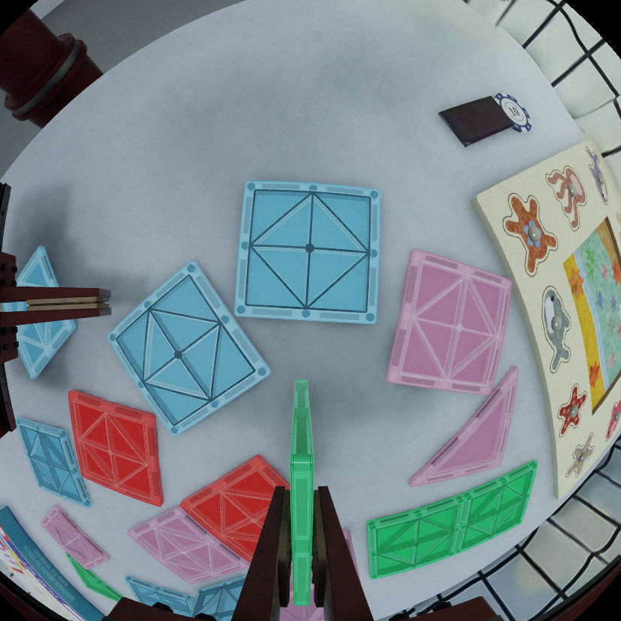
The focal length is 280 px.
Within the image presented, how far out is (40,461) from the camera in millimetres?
139

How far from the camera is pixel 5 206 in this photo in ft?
0.269

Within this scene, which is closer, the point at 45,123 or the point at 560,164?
the point at 560,164

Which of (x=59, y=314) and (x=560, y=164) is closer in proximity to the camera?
(x=59, y=314)

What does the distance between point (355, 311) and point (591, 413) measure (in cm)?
25.0

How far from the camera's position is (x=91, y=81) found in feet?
0.709

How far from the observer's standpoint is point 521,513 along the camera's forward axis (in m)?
0.155

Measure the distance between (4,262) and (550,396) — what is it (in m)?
0.353

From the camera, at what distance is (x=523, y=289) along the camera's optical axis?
14.6 cm

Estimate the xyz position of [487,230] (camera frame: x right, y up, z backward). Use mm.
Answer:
(112, 51, -150)

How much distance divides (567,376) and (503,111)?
210mm

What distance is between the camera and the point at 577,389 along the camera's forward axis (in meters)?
0.151

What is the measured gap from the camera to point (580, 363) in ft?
0.492

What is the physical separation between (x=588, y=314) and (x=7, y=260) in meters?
0.398

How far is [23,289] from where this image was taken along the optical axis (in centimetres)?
7.8

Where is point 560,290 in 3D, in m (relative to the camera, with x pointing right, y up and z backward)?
(0.180, 0.015, -0.147)

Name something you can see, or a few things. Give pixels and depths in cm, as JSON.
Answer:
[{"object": "red square tile", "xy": [104, 438], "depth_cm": 14.1}, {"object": "blue square tile", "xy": [188, 355], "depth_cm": 14.2}, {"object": "pink triangle tile", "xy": [450, 463], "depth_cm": 14.9}, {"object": "wooden animal puzzle board", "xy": [589, 304], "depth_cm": 15.4}]
